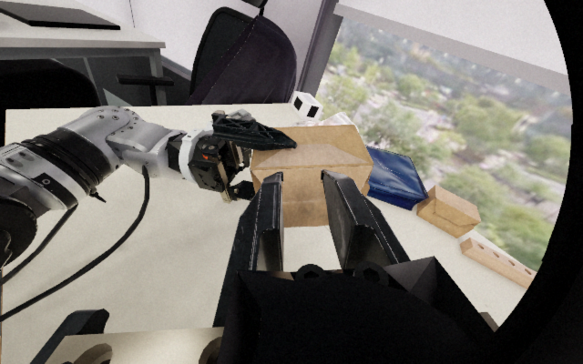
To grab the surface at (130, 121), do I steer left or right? left
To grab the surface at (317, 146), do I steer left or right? right
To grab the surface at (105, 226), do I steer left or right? left
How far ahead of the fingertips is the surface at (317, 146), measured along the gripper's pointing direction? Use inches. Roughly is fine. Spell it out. three inches
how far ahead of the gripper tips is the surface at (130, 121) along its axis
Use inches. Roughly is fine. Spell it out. six inches
